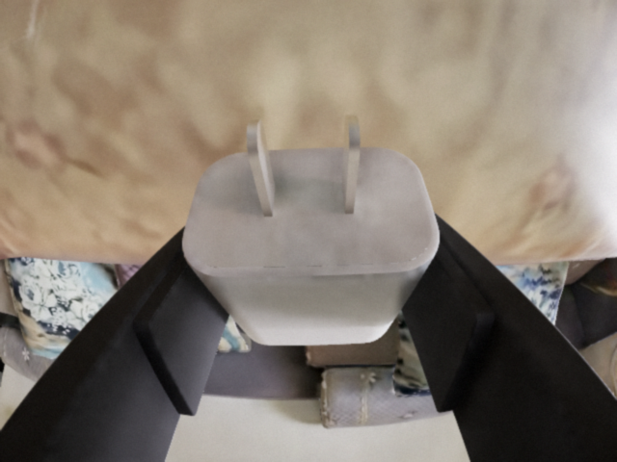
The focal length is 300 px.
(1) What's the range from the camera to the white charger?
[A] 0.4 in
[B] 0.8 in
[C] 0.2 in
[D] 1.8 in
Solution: D
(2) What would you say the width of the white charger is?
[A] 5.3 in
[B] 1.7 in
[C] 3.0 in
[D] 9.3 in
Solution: B
